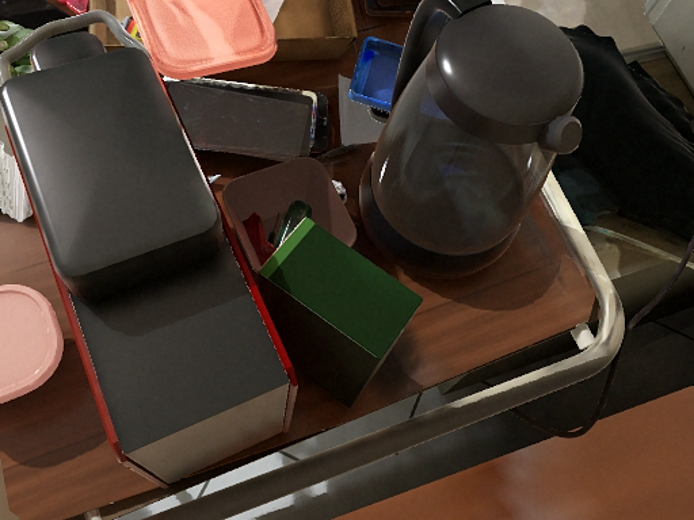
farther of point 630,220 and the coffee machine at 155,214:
point 630,220
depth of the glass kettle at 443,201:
50.1 centimeters
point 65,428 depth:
52.0 centimeters
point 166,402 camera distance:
36.2 centimeters
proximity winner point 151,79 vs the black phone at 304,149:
point 151,79
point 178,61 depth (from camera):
49.9 centimeters
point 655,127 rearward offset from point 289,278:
41.3 centimeters
